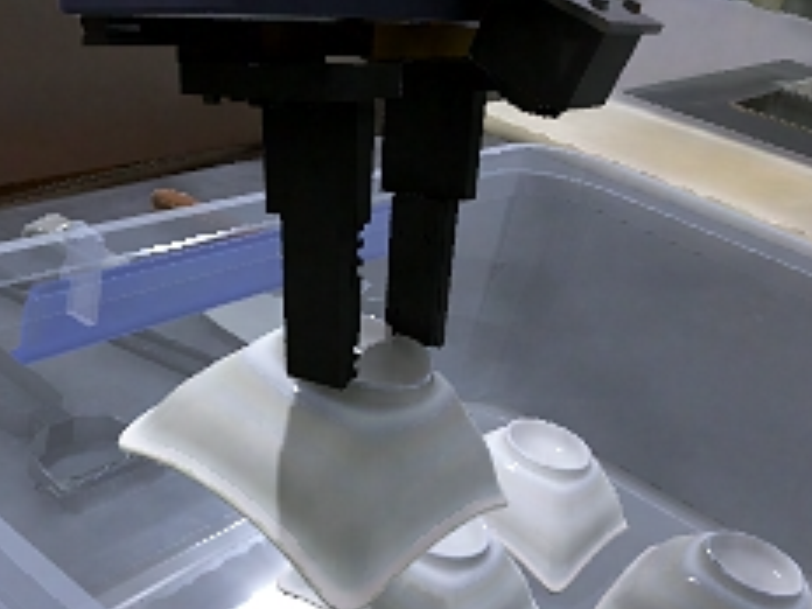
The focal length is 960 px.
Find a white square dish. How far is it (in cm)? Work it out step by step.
Location: (306, 446)
Opposite edges: (239, 350), (400, 573)
Apparent span = √((400 - 239)² + (573 - 350)²) = 275 px
Physical span ≈ 6.8 cm
Depth = focal length · physical span / apparent span = 960 · 6.8 / 275 = 23.7 cm
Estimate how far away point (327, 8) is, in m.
0.160
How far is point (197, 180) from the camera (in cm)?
75.4
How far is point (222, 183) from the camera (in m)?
0.759
